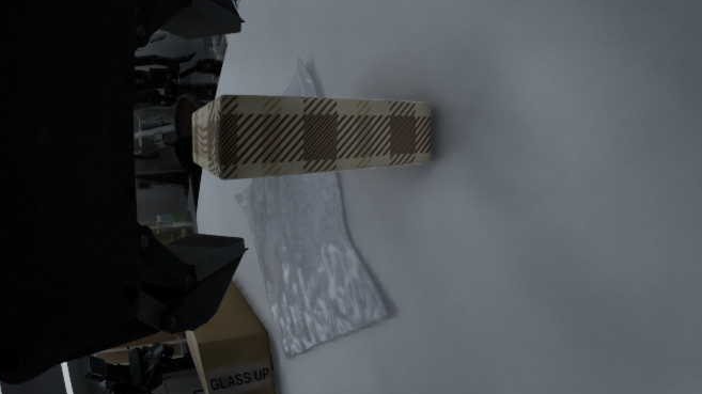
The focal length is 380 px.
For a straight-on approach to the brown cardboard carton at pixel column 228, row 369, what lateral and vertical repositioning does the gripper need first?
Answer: Left by 18.1cm, then down by 31.9cm.
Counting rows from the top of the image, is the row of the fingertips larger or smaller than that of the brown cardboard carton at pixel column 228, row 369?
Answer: Smaller.
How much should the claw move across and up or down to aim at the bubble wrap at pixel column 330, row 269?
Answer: Right by 1.2cm, then down by 10.4cm.
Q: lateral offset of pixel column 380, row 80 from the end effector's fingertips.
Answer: Right by 5.8cm.
